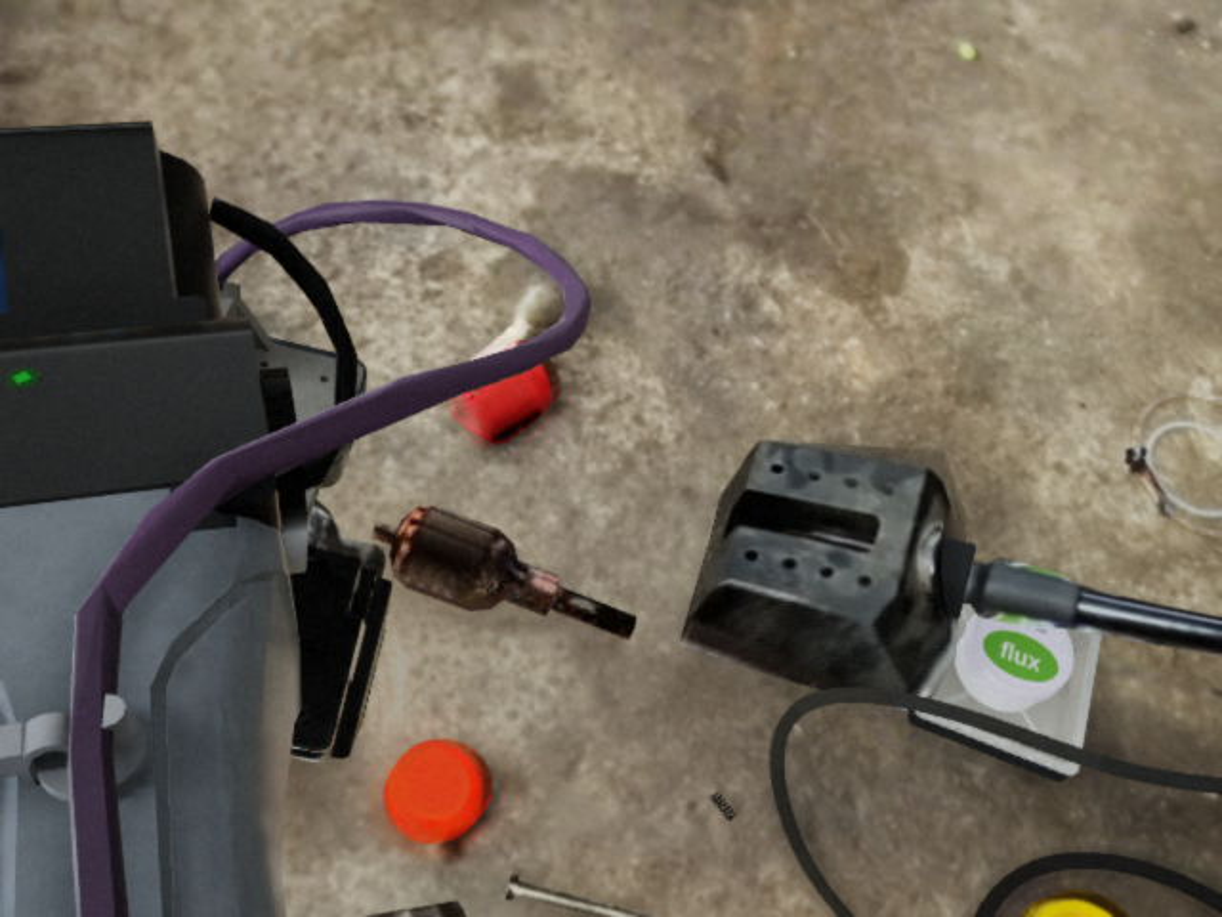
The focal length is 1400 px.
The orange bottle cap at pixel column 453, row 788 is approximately 1.4 in in width.
